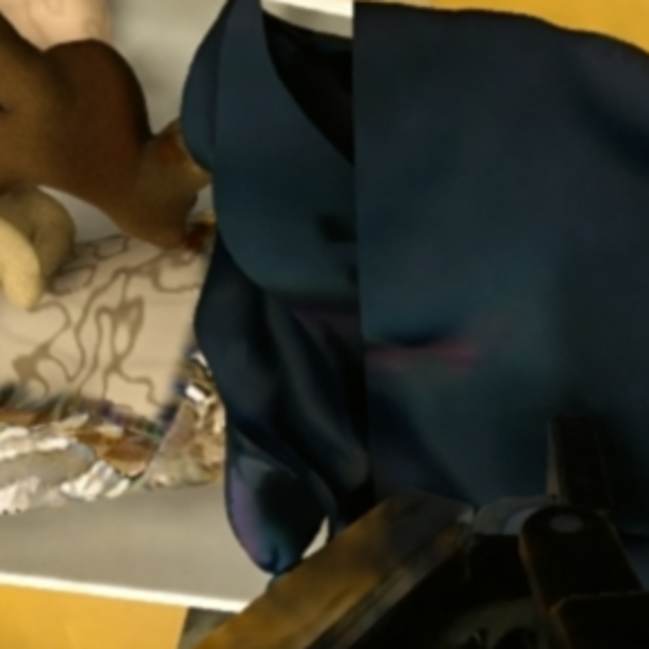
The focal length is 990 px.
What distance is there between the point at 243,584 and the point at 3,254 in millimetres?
194

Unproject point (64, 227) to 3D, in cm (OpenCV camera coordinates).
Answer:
(-13.2, -4.9, 54.0)

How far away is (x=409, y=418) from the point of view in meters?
0.189

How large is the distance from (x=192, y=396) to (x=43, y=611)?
0.296 meters

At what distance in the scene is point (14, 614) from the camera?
71.5cm

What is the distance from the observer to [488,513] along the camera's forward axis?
13.5 centimetres

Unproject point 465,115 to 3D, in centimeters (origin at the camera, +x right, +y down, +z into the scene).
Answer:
(2.1, -3.1, 14.8)

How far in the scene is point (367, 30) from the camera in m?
0.154

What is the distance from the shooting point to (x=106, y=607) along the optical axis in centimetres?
70.8

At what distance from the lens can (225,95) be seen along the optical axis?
18.7cm

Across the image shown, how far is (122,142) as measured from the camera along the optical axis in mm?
477

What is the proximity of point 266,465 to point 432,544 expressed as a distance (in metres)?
0.170

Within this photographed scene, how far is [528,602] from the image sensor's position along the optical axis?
0.115 m

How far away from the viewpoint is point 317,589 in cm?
10.2

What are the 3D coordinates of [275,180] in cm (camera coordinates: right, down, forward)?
(-0.9, -2.6, 18.9)
